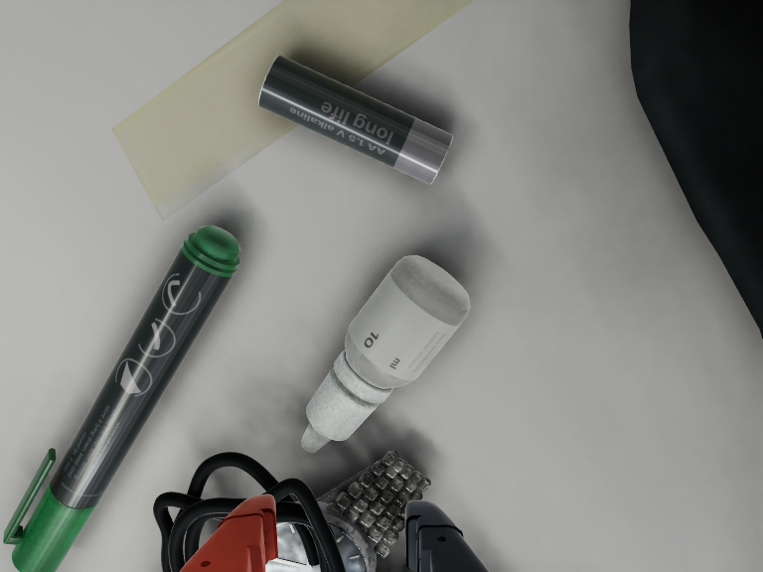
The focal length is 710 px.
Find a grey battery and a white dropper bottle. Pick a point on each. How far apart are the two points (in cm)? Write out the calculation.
Grey battery: at (290, 96), depth ≈ 17.2 cm
White dropper bottle: at (406, 340), depth ≈ 17.9 cm
Offset in the image plane ≈ 6.6 cm
Depth offset = 17.9 - 17.2 = 0.7 cm
Distance = √(offset in the image plane² + depth offset²) = √(6.6² + 0.7²) = 6.6 cm
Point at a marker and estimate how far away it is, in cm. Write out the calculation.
Position in the image: (96, 438)
Edge pixels: (121, 354), (170, 381)
Span in the image = √((170 - 121)² + (381 - 354)²) = 56 px
Physical span ≈ 1.6 cm
Depth = focal length × physical span / span in the image = 710 × 1.6 / 56 = 20.3 cm
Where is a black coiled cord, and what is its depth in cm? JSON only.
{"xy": [192, 502], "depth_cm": 20.1}
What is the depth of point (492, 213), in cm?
19.1
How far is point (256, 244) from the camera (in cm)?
19.8
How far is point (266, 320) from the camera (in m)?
0.205
